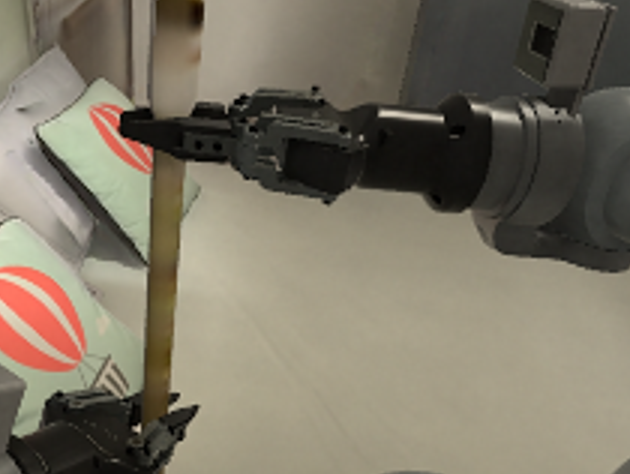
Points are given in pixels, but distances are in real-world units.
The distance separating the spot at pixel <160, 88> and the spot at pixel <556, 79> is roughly twenty-one centimetres.
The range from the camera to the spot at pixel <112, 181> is one hundred fifty-seven centimetres.
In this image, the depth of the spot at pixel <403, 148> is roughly thirty-nine centimetres.
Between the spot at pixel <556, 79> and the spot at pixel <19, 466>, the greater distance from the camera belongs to the spot at pixel <556, 79>.
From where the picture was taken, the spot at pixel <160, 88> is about thirty-six centimetres away.
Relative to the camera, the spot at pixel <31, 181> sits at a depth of one hundred fifty-two centimetres.
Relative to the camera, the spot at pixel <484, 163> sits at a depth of thirty-nine centimetres.
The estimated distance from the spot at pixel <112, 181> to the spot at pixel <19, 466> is one hundred thirty centimetres.
